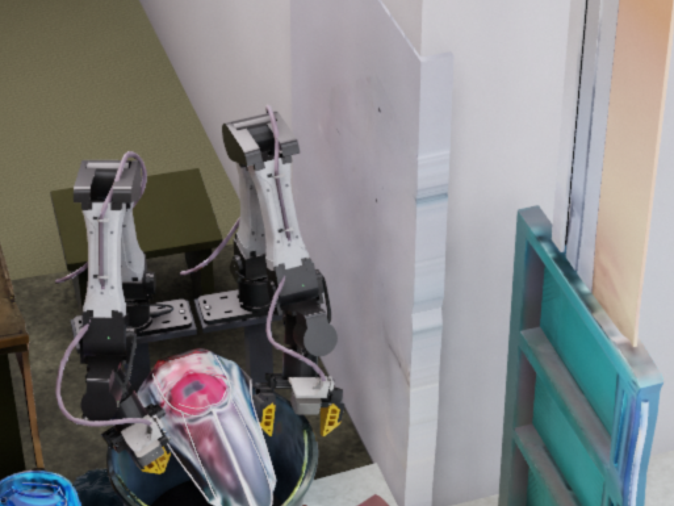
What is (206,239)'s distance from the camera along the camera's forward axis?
361.4 centimetres

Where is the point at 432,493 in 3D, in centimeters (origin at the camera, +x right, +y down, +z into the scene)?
(16.5, 41.4, 328.3)

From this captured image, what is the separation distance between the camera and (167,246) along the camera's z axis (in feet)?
11.807

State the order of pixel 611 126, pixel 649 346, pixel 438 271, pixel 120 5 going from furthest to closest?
pixel 120 5 > pixel 649 346 > pixel 438 271 > pixel 611 126

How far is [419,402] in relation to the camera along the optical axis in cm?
311.8

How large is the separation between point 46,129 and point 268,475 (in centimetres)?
151.8

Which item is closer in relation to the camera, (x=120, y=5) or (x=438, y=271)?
(x=438, y=271)

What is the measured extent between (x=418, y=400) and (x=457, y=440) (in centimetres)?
15.2

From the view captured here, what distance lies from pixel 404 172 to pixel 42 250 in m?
1.267

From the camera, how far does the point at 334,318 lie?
347.4cm

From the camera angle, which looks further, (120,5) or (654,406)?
(120,5)

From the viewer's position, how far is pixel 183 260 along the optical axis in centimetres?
389.7

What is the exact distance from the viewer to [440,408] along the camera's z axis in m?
3.161

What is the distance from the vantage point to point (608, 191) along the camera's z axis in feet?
8.489

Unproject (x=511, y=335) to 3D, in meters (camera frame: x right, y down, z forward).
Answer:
(0.277, 0.131, 3.029)

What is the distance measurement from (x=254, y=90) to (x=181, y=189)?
0.242 metres

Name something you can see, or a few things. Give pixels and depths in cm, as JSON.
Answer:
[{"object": "teal door", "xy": [564, 427], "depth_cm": 298.8}]

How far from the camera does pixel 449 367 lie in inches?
122.43
